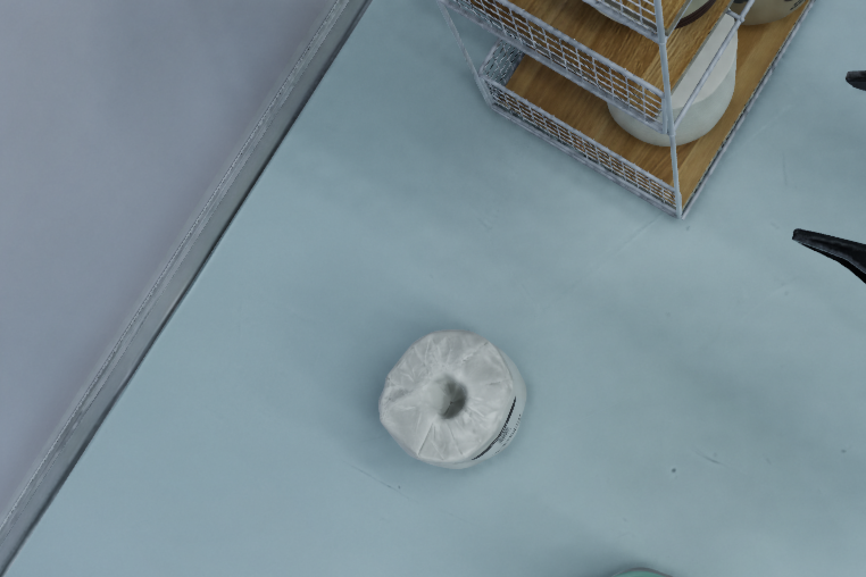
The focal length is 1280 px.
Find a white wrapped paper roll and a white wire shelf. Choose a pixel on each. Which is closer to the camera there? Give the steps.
White wrapped paper roll: pixel (446, 401), depth ≈ 104.8 cm
White wire shelf: pixel (660, 39), depth ≈ 71.4 cm
Depths: 71.4 < 104.8
Closer to the camera: white wire shelf
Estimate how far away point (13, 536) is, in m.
1.18
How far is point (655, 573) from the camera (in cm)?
107.7
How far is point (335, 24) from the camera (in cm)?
117.8
